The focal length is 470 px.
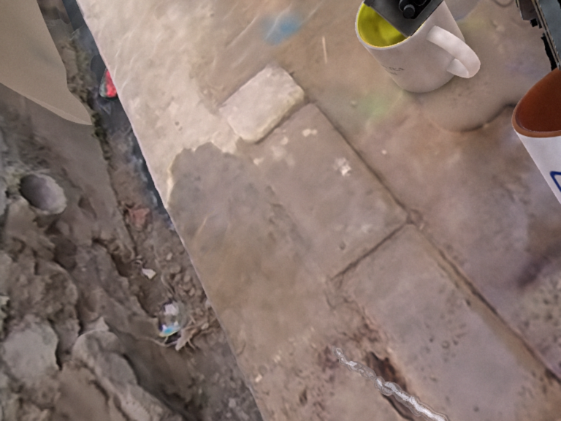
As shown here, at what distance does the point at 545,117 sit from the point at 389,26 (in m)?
0.285

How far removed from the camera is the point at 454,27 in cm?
46.9

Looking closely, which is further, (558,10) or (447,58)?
(447,58)

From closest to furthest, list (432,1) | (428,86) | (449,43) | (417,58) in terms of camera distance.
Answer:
(432,1), (449,43), (417,58), (428,86)

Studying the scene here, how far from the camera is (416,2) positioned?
0.204 metres

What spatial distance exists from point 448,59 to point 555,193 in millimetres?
262

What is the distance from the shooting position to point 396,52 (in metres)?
0.449

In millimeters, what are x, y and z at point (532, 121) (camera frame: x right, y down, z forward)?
(143, -50, 268)

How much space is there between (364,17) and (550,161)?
1.003ft

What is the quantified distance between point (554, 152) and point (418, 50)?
252 millimetres

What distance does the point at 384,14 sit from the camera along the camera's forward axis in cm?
22.3

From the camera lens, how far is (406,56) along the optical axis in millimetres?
454

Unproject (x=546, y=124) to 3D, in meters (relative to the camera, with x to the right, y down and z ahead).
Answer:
(0.154, -0.050, 0.274)

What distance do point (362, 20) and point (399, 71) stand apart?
2.50 inches

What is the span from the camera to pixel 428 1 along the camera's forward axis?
0.204 metres

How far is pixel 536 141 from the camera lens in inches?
9.17

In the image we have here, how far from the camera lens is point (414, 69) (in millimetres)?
474

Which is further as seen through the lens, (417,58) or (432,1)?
(417,58)

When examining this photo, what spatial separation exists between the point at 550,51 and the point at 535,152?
0.230 feet

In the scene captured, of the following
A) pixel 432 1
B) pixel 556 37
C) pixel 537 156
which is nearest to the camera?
pixel 556 37

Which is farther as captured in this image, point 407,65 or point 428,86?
point 428,86

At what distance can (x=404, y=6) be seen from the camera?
8.15 inches

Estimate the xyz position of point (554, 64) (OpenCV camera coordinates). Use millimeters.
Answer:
(157, -84, 272)
